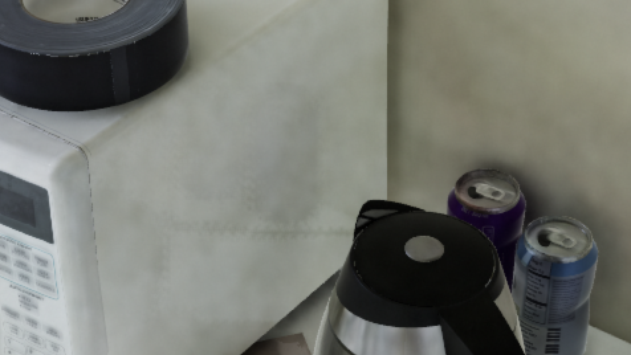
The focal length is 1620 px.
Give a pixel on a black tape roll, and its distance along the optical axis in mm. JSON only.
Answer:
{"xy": [51, 8], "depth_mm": 1187}

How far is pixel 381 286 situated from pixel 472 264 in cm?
6.7

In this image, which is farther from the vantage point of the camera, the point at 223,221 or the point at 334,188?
the point at 334,188

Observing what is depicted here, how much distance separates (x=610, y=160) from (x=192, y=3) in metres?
0.36

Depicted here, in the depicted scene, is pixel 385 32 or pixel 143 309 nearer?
pixel 143 309

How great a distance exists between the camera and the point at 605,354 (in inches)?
53.82

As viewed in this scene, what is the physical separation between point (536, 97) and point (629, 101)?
0.281 ft

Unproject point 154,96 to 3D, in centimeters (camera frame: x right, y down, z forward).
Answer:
(-11.2, -5.7, 112.8)

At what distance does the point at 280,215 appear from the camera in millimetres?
1312

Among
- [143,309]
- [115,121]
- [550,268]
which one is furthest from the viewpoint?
[550,268]

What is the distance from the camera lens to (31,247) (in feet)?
3.69

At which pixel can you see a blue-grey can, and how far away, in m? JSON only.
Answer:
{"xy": [553, 266], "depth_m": 1.283}

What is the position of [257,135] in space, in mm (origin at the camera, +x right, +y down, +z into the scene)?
(-44, -32, 1241)

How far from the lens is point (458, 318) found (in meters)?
1.09

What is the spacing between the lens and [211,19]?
1.21 m

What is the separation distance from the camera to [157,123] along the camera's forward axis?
1.13 metres

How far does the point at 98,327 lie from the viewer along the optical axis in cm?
116.5

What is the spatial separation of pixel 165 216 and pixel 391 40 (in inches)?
12.07

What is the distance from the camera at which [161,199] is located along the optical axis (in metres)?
1.17
